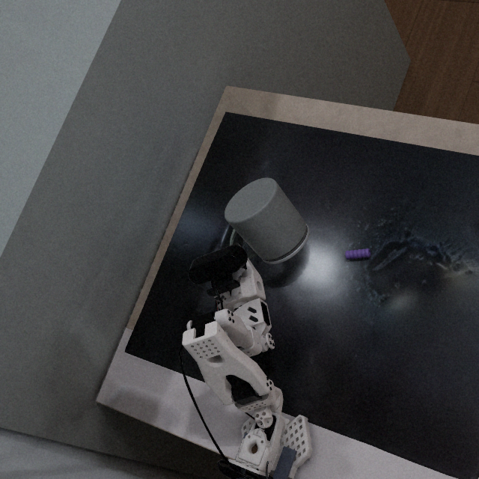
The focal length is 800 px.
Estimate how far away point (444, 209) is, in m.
1.19
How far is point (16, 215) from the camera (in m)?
1.10
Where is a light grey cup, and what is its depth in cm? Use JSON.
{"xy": [258, 208], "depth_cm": 113.8}
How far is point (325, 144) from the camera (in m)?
1.32
